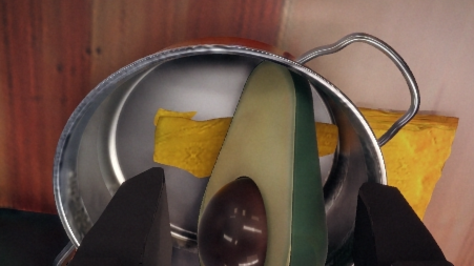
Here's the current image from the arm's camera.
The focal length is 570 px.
<question>Compute the x-y correction (end-effector frame, no approach) needed to point the gripper at pixel 44,7. In m, please. No need to be exact. Count right and down as positive.</question>
<answer>[-0.07, -0.05]</answer>
<question>What's the remaining forward stroke to pixel 44,7 (m)? No need to be exact.</question>
<answer>0.04</answer>
<question>On which side, left or right, of the fingers is pixel 462,146?</question>
<answer>right</answer>
